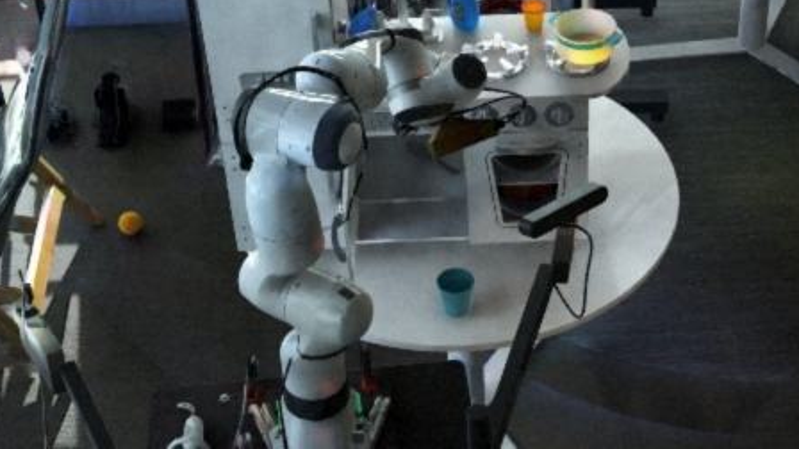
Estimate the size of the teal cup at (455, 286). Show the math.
Actual size ≈ 10.4 cm
Edge pixels: (455, 267), (455, 316)
Size in the image = 316 − 267 = 49 px
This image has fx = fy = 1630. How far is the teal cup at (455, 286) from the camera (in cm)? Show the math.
Distance from the camera = focal length × actual size / size in the image = 1630 × 10.4 / 49 = 346.0 cm
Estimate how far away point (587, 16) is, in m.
3.34
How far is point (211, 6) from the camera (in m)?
3.13
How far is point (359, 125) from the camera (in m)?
2.54
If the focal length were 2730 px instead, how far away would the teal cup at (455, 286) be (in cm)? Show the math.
Distance from the camera = focal length × actual size / size in the image = 2730 × 10.4 / 49 = 579.4 cm
